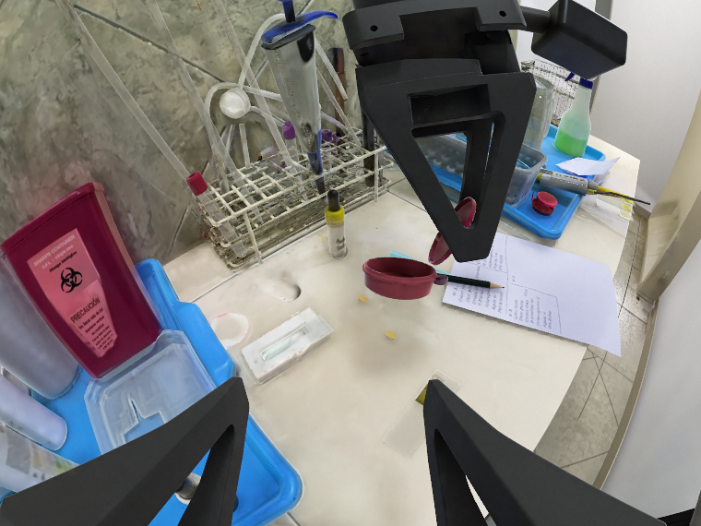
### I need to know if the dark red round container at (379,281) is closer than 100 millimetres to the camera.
nope

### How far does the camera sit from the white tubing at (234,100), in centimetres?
29.1 centimetres

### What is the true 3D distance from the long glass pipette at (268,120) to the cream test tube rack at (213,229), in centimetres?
13.2 centimetres

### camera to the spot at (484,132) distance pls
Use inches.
6.0 inches

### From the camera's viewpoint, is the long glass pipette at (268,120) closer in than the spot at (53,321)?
nope

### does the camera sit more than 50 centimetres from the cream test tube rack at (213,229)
nope

